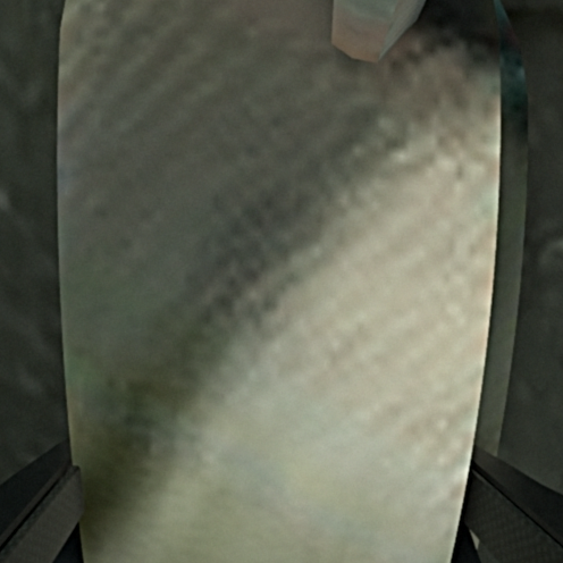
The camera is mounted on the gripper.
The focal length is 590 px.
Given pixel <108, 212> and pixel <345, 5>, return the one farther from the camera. Pixel <108, 212>.
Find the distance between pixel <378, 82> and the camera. 7.6 cm.
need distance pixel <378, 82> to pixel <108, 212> 4.1 cm.
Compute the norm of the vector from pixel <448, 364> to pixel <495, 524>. 2.4 cm.
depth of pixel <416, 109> 7.6 cm.
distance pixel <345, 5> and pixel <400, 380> 5.0 cm.
